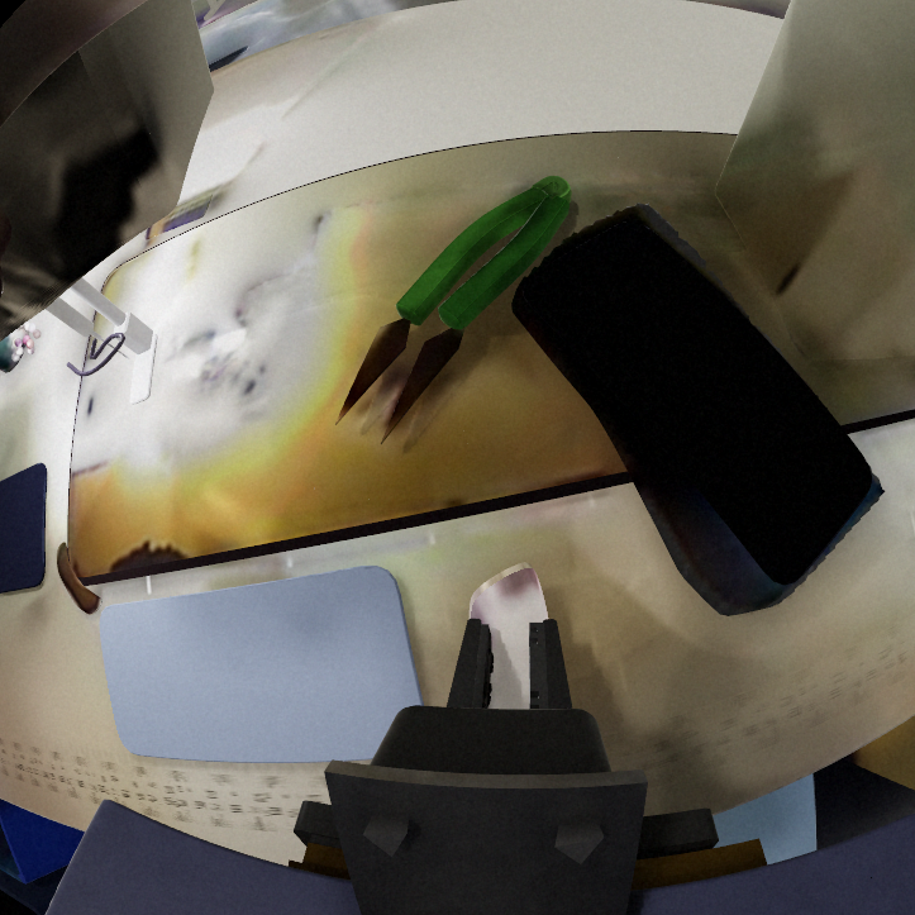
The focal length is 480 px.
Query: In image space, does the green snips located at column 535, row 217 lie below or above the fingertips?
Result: above
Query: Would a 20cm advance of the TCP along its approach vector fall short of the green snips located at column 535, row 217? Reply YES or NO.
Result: NO
